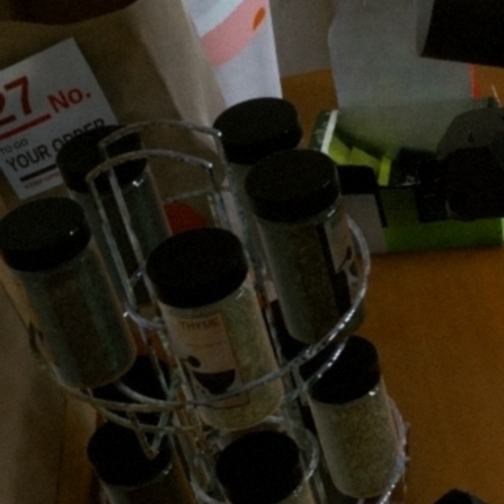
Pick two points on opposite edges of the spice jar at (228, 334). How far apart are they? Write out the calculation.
Real span ~ 4.3 cm
Endpoints: (176, 351), (264, 323)
Span in the image = sqrt((264 - 176)**2 + (351 - 323)**2) = 92 px
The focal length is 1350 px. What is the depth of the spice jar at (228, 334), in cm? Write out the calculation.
Depth = focal length * real span / span in the image = 1350 * 4.3 / 92 = 63.1 cm
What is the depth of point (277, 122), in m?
0.674
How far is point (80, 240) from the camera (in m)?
0.637
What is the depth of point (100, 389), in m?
0.750
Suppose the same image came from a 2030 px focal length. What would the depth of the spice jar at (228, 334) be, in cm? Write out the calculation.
Depth = focal length * real span / span in the image = 2030 * 4.3 / 92 = 94.9 cm
